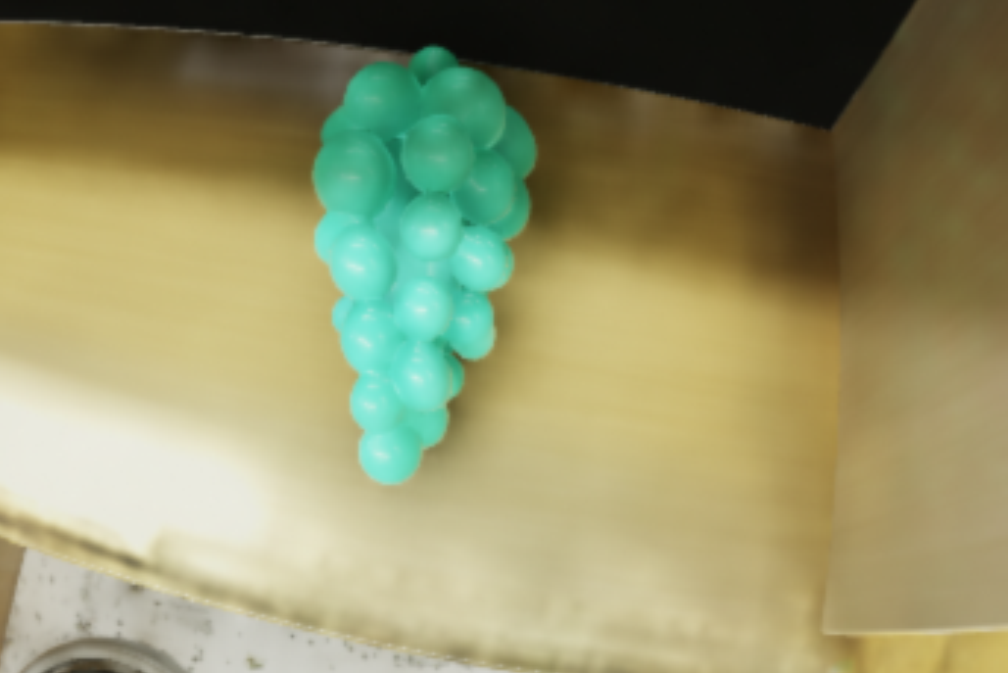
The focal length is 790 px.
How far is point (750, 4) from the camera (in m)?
0.150
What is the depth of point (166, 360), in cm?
15.8
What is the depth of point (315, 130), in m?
0.180
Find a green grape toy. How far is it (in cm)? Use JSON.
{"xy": [424, 171], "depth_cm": 12.9}
